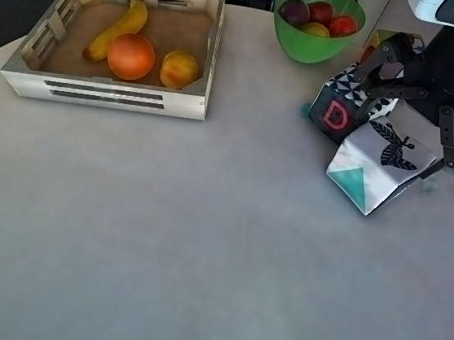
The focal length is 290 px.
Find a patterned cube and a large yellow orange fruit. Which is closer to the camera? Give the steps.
Patterned cube: pixel (384, 170), depth ≈ 32.2 cm
Large yellow orange fruit: pixel (181, 68), depth ≈ 43.7 cm
Compare the depths: 32.2 < 43.7
Answer: patterned cube
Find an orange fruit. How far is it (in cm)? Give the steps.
Position in the image: (128, 48)
Opposite edges: (107, 56), (154, 56)
Apparent size = 154 - 107 = 47 px
Actual size ≈ 7.1 cm
Depth = focal length × actual size / apparent size = 290 × 7.1 / 47 = 43.8 cm
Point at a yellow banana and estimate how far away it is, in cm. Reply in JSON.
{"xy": [140, 13], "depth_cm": 53.8}
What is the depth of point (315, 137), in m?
0.45
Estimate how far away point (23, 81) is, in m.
0.43
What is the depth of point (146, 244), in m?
0.34
